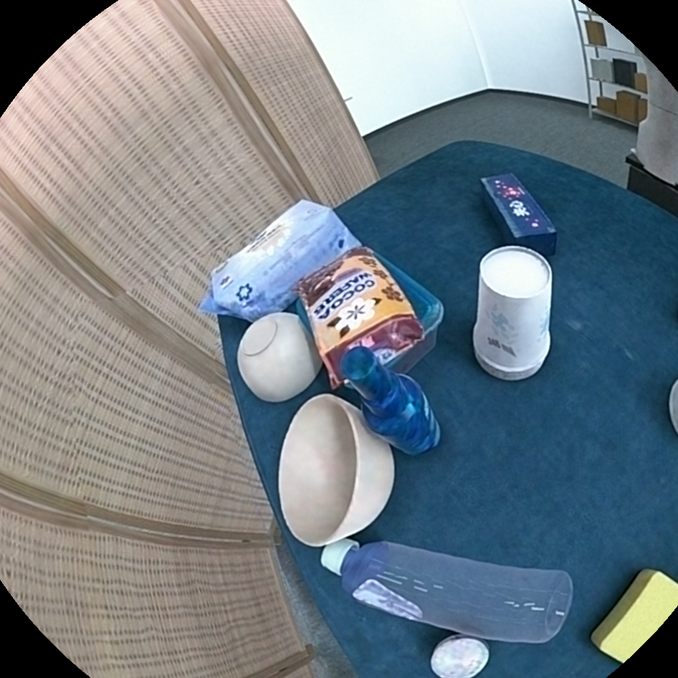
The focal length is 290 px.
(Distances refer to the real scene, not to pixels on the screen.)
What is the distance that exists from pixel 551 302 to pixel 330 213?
305 millimetres

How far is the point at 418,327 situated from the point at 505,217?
0.689 feet

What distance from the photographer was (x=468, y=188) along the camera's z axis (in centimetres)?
41.1

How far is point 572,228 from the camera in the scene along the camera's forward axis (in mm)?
278

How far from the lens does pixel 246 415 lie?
0.341 metres

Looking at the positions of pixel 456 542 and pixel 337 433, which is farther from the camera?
pixel 337 433

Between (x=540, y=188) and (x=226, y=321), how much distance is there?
1.910 feet

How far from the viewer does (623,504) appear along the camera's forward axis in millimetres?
119

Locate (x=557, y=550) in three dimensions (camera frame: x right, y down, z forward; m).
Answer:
(0.166, 0.160, 0.130)

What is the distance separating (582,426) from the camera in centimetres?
17.3

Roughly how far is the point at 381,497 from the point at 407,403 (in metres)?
0.069

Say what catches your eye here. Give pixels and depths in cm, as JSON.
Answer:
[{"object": "white paper cups", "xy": [516, 327], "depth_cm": 17.8}, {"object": "beige bowl", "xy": [325, 444], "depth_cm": 25.6}, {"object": "dark blue box", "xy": [502, 191], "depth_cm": 31.8}, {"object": "translucent plastic bottle", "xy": [494, 610], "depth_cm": 9.6}, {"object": "blue bottle", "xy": [399, 410], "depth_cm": 15.3}]

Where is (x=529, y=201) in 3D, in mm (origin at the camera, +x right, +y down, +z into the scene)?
(244, -181, 287)

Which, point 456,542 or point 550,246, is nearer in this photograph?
point 456,542

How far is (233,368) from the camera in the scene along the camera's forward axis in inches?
15.88

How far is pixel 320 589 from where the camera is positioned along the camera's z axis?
0.189m

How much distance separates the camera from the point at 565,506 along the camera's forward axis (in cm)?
14.7

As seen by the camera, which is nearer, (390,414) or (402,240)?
(390,414)
